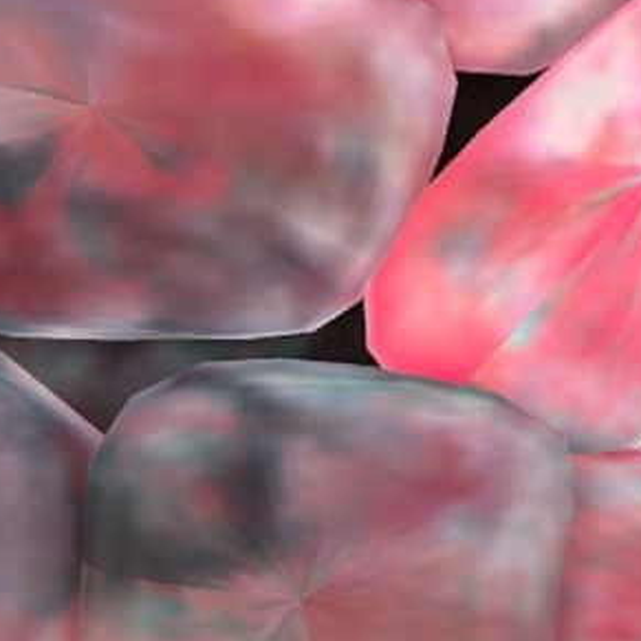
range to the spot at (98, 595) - 12 centimetres
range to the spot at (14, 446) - 12 centimetres
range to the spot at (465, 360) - 12 centimetres
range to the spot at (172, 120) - 12 centimetres
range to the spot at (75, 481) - 12 centimetres
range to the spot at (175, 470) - 11 centimetres
